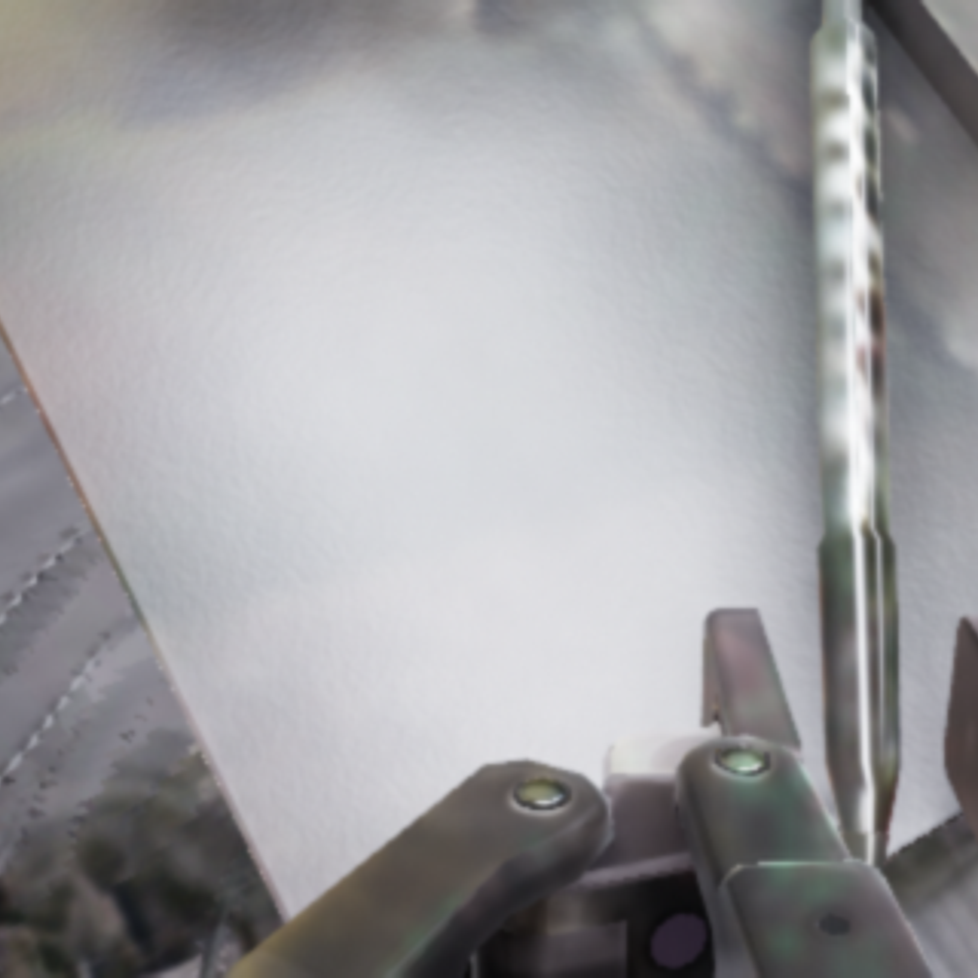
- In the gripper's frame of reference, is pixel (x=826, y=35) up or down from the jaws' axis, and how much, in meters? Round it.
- You'd move 0.08 meters up.
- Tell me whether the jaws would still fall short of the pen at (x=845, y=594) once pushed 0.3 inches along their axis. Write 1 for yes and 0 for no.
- 1
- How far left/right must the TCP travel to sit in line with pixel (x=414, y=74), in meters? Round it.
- 0.06 meters left, approximately.
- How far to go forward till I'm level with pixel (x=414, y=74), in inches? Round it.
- About 3 inches.
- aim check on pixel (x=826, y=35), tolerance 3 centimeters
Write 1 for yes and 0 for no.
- 0
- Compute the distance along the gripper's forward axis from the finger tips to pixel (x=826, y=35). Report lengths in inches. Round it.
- Around 3 inches to go.
